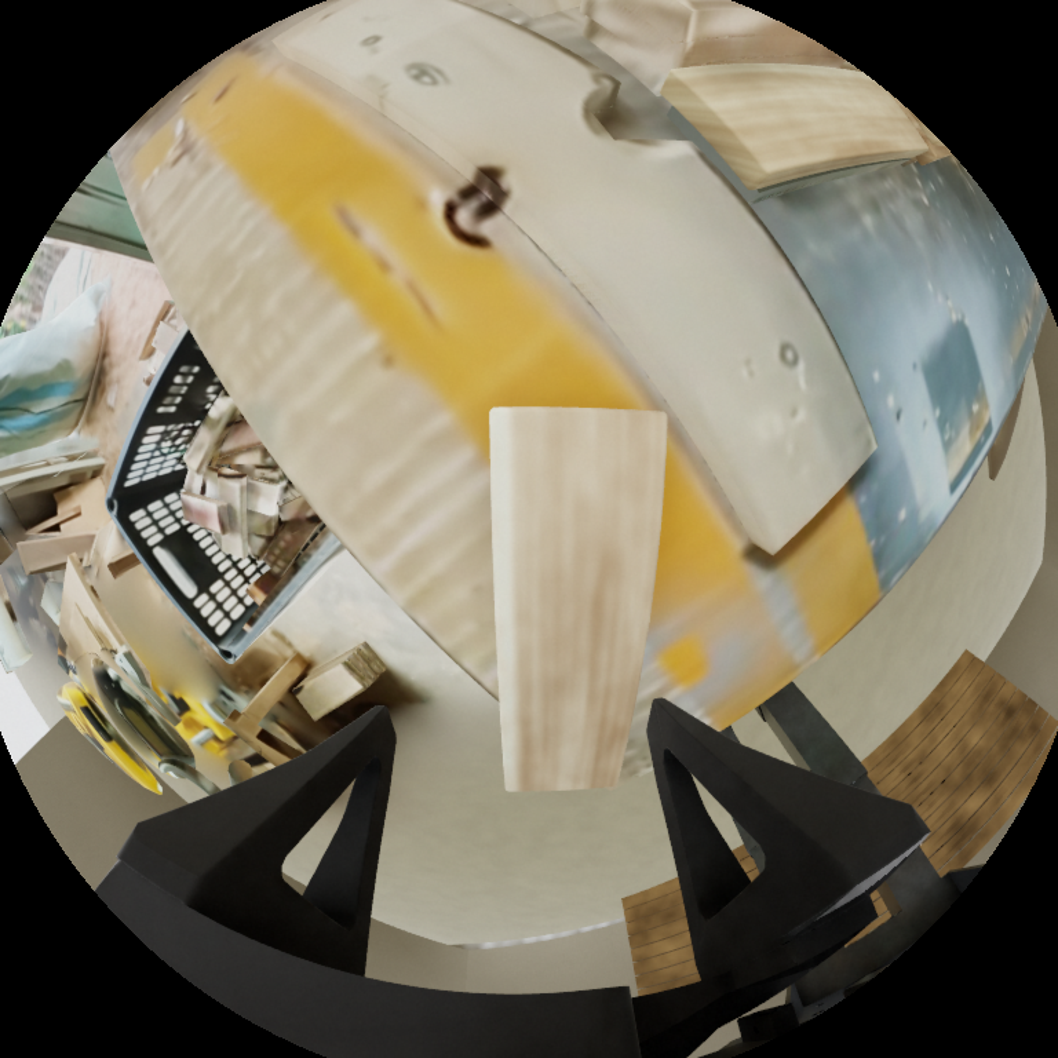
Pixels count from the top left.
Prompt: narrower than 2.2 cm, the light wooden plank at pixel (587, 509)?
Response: no

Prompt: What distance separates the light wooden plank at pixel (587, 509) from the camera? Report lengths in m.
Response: 0.104 m

